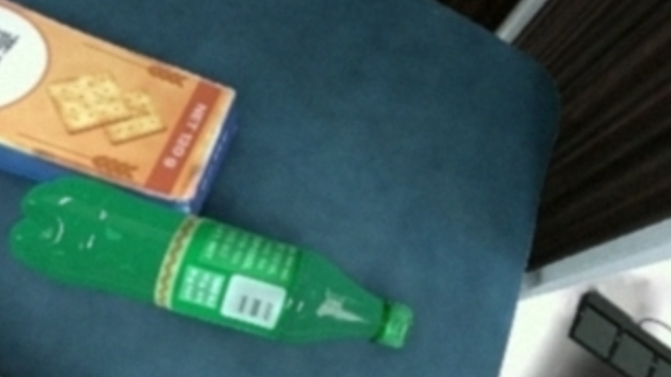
Which is the more distant of the black rectangular slab and the green plastic bottle @ (130, 255)?
black rectangular slab

Report the longest visible dimension of the green plastic bottle @ (130, 255). Report lengths in cm.
21.6

Quick one: is the green plastic bottle @ (130, 255) under 2cm wide? (Y/N)
N

